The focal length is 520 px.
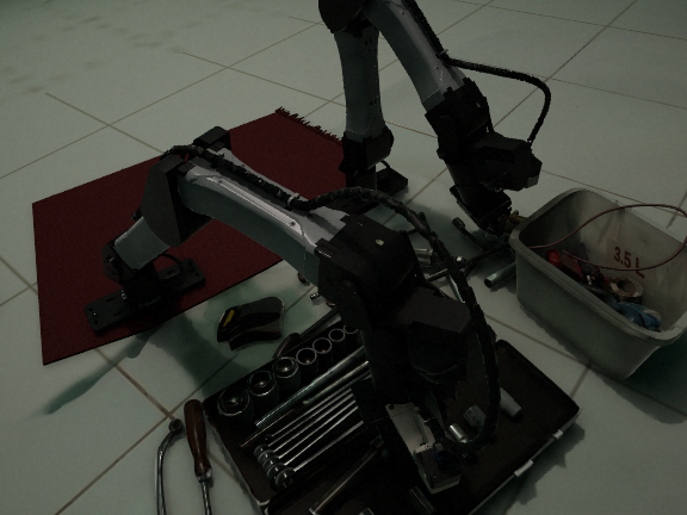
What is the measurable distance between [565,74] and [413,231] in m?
0.80

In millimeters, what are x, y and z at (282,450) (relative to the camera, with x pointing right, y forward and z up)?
(-80, 677, -251)

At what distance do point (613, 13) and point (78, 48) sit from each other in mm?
1852

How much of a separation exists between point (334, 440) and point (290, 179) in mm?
634

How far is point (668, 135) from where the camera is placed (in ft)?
3.90

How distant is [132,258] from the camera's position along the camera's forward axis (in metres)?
0.75

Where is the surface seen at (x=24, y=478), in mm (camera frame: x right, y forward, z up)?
(-425, 686, -295)

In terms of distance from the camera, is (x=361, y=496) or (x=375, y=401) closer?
(x=375, y=401)

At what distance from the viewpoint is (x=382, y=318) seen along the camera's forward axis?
18.63 inches

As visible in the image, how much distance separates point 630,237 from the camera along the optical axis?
2.595ft

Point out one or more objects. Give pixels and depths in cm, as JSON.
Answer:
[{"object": "combination wrench", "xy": [317, 407], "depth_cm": 71.5}, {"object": "long silver bar", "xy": [352, 358], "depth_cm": 77.6}]

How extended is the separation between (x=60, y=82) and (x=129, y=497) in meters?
1.45

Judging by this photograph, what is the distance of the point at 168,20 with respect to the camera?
2.00 meters

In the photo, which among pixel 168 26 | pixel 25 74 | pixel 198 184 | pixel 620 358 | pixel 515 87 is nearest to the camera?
pixel 198 184

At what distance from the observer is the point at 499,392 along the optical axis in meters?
0.38

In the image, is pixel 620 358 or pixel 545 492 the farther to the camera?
pixel 620 358

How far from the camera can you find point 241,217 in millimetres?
510

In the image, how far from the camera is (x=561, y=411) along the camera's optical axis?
0.68 meters
